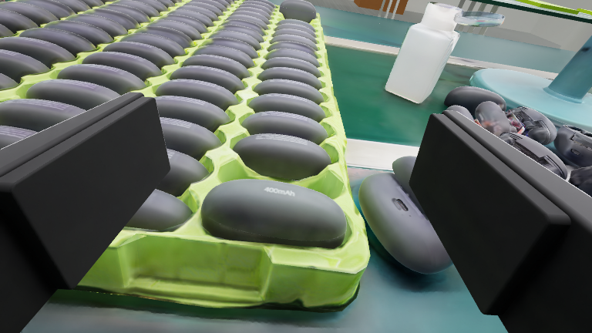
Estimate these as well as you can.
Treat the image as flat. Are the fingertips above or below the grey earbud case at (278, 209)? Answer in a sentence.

In the image, the fingertips are above the grey earbud case at (278, 209).

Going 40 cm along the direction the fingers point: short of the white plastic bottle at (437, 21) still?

no

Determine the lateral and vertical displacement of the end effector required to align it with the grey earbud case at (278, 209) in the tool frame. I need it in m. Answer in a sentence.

Aligning the claw with the grey earbud case at (278, 209) in the gripper's own frame takes 0.007 m left and 0.041 m down.

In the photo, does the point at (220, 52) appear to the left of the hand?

yes

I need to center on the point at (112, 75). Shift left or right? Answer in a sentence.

To bring the tool in line with the point at (112, 75), nudge it left.

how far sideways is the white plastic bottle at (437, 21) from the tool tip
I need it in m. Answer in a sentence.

The sideways correction needed to align the end effector with the white plastic bottle at (437, 21) is 0.149 m right.

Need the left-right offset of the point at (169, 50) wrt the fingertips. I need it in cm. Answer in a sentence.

The left/right gap between the gripper fingers and the point at (169, 50) measures 13.8 cm left.

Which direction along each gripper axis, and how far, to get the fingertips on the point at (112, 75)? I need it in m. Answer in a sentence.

The hand-frame displacement from the fingertips to the point at (112, 75) is 0.145 m left, 0.014 m down and 0.143 m forward.

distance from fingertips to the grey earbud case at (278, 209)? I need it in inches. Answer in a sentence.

The grey earbud case at (278, 209) lies roughly 1.8 in from the fingertips.

